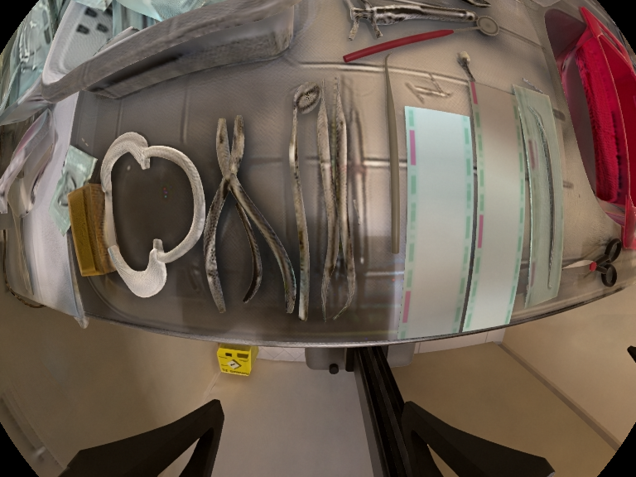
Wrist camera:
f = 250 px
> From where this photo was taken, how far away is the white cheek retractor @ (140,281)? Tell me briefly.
Approximately 0.146 metres.
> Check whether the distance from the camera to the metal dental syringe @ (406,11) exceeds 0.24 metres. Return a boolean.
False
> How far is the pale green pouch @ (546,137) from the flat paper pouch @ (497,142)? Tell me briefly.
Close to 0.059 metres.
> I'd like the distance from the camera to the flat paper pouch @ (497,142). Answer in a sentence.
The flat paper pouch @ (497,142) sits about 0.141 metres away.
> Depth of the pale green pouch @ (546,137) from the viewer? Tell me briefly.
Depth: 0.135 metres.
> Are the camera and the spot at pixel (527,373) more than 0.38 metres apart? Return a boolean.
True
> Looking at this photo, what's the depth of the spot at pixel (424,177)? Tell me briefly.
About 0.145 metres.
